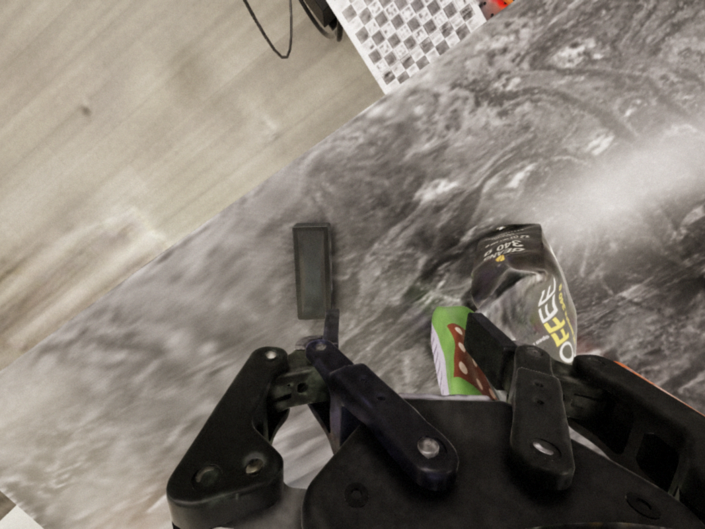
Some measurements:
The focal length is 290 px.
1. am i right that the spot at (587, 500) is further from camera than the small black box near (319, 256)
No
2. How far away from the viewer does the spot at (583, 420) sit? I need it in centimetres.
Approximately 11.4 centimetres.
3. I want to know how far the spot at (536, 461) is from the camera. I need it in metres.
Looks like 0.066 metres.
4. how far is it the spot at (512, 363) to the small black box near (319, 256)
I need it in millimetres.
Somewhere around 253 millimetres.
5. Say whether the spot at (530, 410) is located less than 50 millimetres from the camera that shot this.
No
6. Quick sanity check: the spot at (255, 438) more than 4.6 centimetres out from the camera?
Yes
